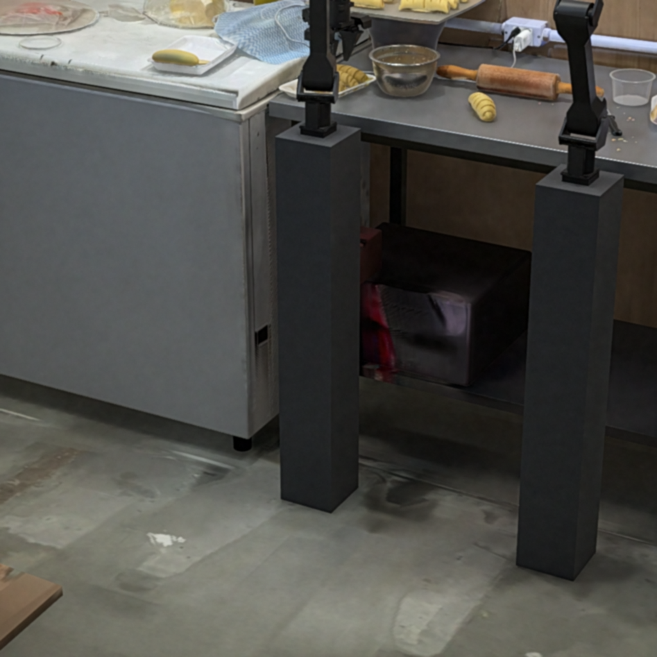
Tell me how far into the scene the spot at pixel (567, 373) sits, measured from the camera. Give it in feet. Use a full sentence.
The photo places the spot at pixel (567, 373) at a depth of 12.2 feet.
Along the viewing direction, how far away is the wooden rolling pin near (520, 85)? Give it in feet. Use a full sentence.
From the viewpoint of this photo, the wooden rolling pin near (520, 85) is 13.4 feet away.
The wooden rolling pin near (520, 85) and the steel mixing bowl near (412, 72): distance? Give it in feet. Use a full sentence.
The distance separating the wooden rolling pin near (520, 85) and the steel mixing bowl near (412, 72) is roughly 0.8 feet.
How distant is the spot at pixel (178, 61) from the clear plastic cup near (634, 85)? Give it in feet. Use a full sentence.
The spot at pixel (178, 61) lies at a distance from the clear plastic cup near (634, 85) of about 3.4 feet.
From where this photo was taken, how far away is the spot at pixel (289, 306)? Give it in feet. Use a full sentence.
Measured from the camera, the spot at pixel (289, 306) is 13.2 feet away.
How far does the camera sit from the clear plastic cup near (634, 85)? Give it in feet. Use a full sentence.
The clear plastic cup near (634, 85) appears at a camera distance of 13.2 feet.
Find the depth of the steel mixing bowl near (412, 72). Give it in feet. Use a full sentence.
In this image, the depth of the steel mixing bowl near (412, 72) is roughly 13.3 feet.
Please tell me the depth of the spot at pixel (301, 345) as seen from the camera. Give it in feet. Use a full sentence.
The range from the camera to the spot at pixel (301, 345) is 13.3 feet.
